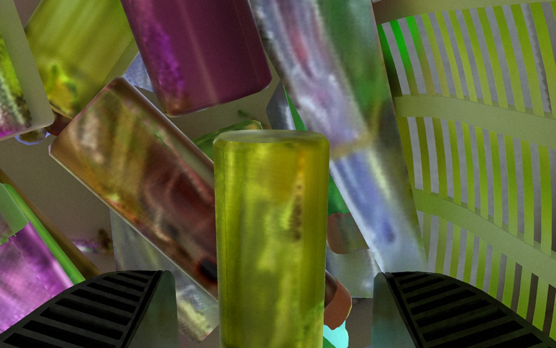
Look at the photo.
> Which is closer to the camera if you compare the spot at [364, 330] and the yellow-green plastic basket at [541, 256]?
the yellow-green plastic basket at [541, 256]
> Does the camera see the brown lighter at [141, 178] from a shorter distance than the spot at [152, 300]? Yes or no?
no
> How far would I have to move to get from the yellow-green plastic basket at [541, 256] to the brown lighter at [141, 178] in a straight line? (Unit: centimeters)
8.0 cm
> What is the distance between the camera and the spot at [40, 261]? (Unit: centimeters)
12.9 cm
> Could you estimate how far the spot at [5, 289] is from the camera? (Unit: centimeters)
12.8 cm
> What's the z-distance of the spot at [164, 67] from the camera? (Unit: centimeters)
10.5 cm
